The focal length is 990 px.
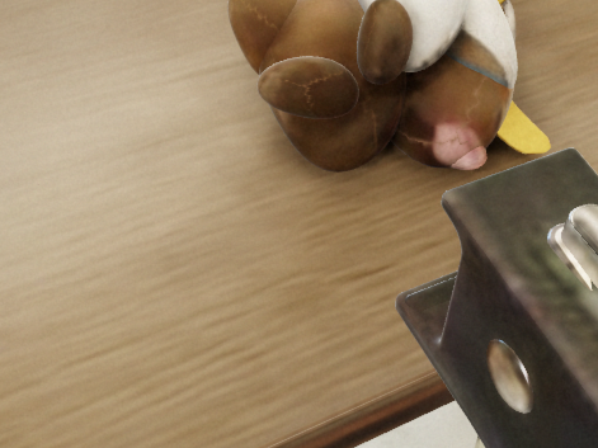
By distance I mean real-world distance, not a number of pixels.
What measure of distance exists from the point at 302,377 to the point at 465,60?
0.08 meters

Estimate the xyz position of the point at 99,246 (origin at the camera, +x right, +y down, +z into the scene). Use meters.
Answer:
(-0.042, 0.005, 0.207)

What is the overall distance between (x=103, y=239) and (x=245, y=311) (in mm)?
36

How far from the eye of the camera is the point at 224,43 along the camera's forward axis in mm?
249

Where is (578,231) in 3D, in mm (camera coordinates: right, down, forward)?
(26, 1, 91)

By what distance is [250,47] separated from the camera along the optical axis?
0.22m

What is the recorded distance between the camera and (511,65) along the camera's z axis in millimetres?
214

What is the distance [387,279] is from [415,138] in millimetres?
35

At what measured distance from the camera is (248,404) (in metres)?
0.18

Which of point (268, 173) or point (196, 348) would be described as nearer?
point (196, 348)

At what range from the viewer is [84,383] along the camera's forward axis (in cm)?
18.6

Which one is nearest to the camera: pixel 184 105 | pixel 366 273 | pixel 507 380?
pixel 507 380

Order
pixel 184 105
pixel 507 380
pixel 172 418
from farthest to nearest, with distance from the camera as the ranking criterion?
pixel 184 105 → pixel 172 418 → pixel 507 380

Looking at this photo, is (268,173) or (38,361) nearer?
(38,361)

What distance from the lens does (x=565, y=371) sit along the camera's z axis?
86 mm

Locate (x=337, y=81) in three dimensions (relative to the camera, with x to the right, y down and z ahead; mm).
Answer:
(8, -28, 197)

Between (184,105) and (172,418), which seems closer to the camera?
(172,418)

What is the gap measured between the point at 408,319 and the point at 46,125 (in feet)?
0.46

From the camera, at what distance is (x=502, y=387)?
9.7cm

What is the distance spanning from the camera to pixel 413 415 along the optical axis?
0.641ft

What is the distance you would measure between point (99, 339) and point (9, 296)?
0.072 ft

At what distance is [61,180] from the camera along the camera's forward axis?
0.718ft

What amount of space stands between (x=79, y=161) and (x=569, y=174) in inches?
5.73
